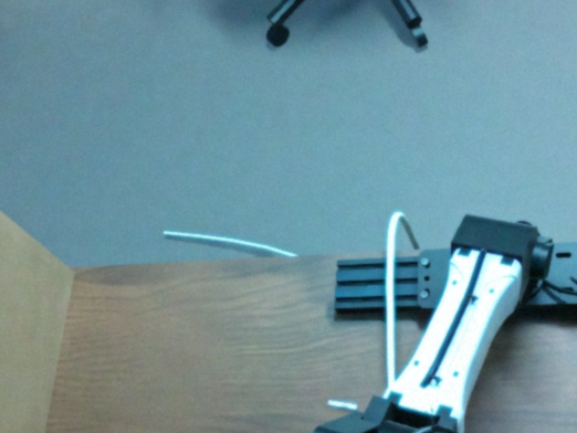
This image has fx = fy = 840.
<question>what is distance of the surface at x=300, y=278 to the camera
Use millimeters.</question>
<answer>approximately 1003mm</answer>
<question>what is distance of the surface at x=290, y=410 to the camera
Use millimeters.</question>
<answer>approximately 933mm</answer>
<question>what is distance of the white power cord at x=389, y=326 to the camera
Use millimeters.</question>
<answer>approximately 914mm</answer>
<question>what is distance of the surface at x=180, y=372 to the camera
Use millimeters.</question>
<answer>approximately 995mm</answer>
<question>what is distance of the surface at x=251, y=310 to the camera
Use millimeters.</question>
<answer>approximately 1003mm</answer>
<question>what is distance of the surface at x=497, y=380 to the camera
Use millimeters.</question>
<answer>approximately 878mm</answer>
